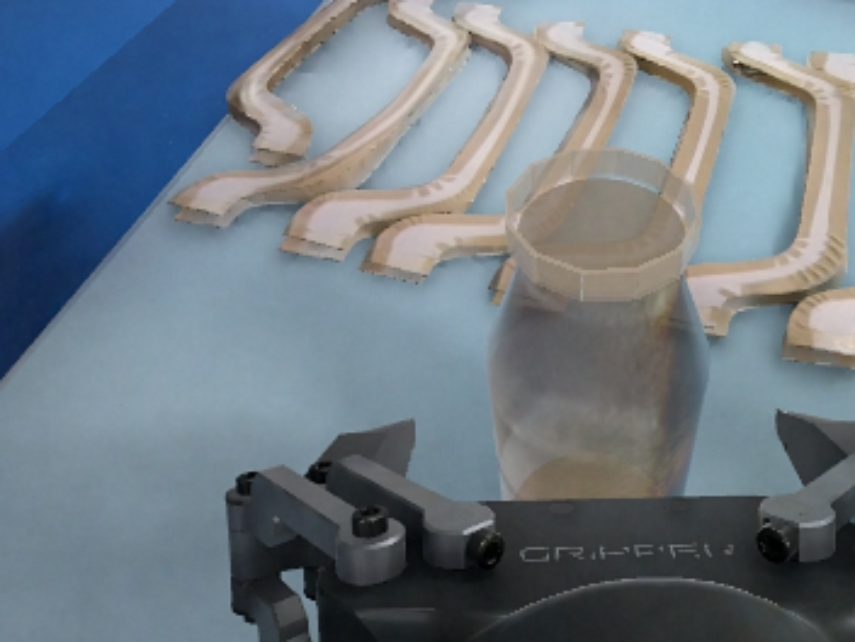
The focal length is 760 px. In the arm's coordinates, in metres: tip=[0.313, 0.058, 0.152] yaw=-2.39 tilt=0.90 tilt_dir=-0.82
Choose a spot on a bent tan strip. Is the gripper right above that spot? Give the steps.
Bent tan strip: pixel (827, 263)
Spot straight below the gripper: (587, 538)
Offset right in the picture ≈ 0.124 m
Offset up in the picture ≈ 0.132 m
Picture right, in the arm's axes = (cos(yaw), sin(yaw)) = (cos(-2.39), sin(-2.39)) = (-0.731, -0.683)
Picture up, in the arm's axes = (-sin(yaw), cos(yaw)) = (0.683, -0.731)
Move = offset right * picture right + offset up * picture up = 0.124 * (-0.731, -0.683) + 0.132 * (0.683, -0.731) = (0.000, -0.181) m
Goal = tip + move = (0.313, 0.058) + (0.000, -0.181) = (0.313, -0.123) m
Length of the move = sqrt(0.000^2 + (-0.181)^2) = 0.181 m
Lined up (within 0.02 m)? 0.181 >= 0.02, so no
